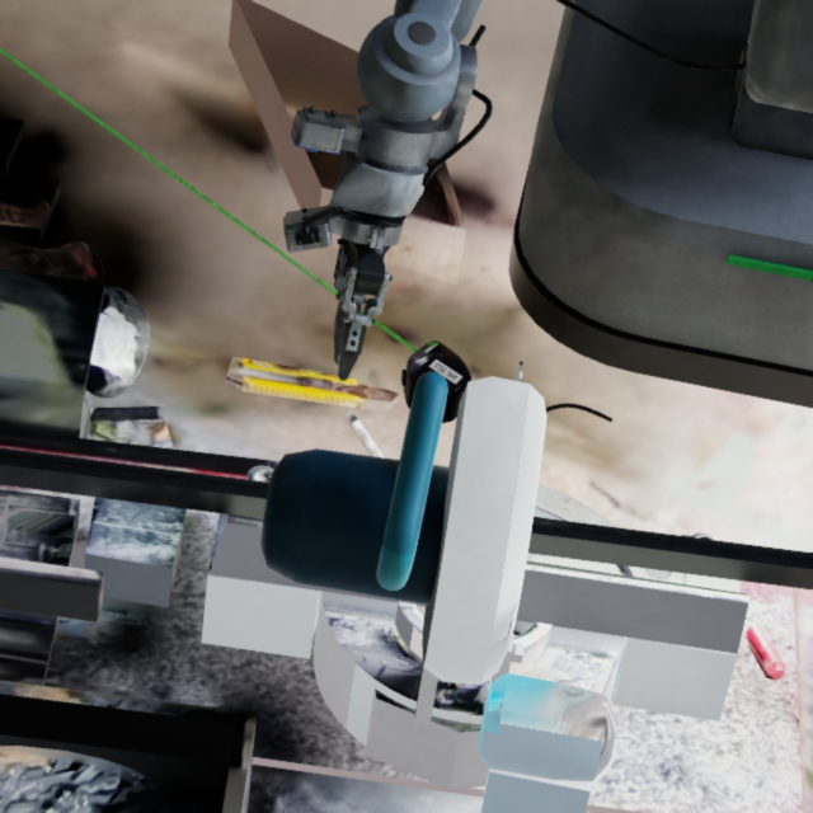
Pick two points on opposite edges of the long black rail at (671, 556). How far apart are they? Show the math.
Physical span ≈ 3.3 cm
Edges: (670, 571), (674, 535)
Apparent span = √((674 − 670)² + (571 − 535)²) = 36 px
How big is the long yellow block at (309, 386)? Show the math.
Physical span ≈ 17.0 cm
Edges: (228, 371), (395, 402)
Apparent span = √((395 − 228)² + (402 − 371)²) = 170 px
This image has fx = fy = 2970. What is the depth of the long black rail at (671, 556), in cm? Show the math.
Distance = focal length × physical span / apparent span = 2970 × 3.3 / 36 = 272.2 cm
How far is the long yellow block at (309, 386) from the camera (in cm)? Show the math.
Distance = focal length × physical span / apparent span = 2970 × 17.0 / 170 = 297.0 cm
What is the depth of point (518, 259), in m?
3.05
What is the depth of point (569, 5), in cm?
282.4
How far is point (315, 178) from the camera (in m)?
3.14
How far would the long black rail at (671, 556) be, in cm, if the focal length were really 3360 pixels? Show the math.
Distance = focal length × physical span / apparent span = 3360 × 3.3 / 36 = 308.0 cm
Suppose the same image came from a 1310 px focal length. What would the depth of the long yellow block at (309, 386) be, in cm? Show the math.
Distance = focal length × physical span / apparent span = 1310 × 17.0 / 170 = 131.0 cm
